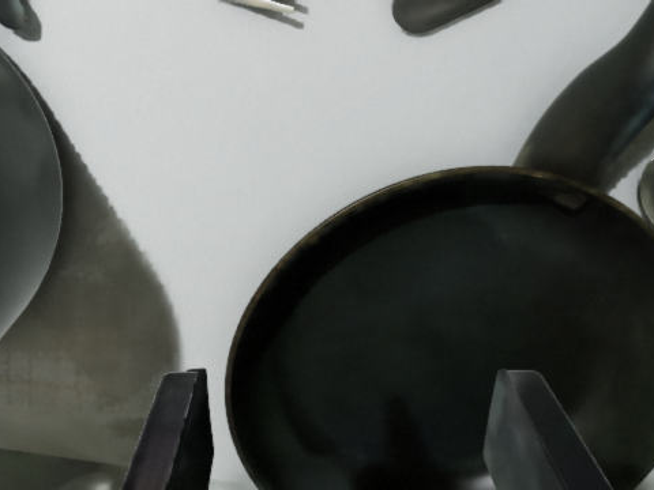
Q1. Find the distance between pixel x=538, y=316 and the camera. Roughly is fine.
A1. 28 cm

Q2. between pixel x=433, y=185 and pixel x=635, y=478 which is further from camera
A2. pixel x=635, y=478

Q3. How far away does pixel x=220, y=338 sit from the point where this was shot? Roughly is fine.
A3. 28 cm

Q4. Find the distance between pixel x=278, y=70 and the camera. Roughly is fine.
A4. 23 cm

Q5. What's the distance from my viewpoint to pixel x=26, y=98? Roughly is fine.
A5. 22 cm

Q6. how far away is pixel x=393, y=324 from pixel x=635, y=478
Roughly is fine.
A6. 13 cm

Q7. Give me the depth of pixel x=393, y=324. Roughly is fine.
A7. 28 cm

